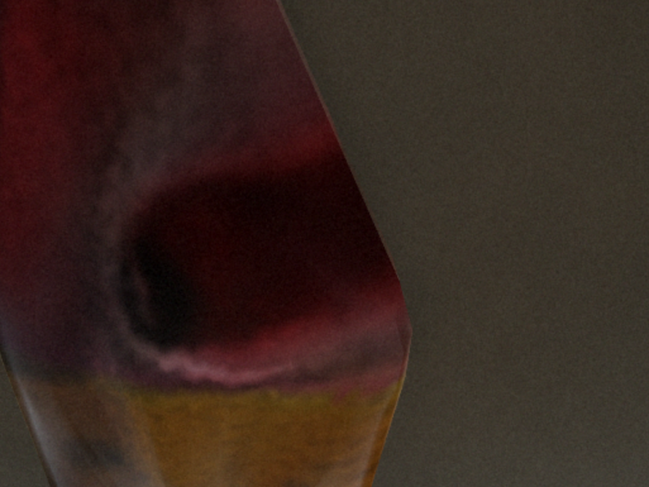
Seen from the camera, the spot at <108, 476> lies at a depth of 5.7 cm.
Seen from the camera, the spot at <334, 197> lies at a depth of 4.2 cm.
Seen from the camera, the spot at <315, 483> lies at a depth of 5.8 cm.
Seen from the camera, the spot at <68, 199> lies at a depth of 4.0 cm.
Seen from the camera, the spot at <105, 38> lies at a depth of 3.4 cm.
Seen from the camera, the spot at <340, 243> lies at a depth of 4.4 cm.
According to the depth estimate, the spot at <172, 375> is 4.8 cm from the camera.
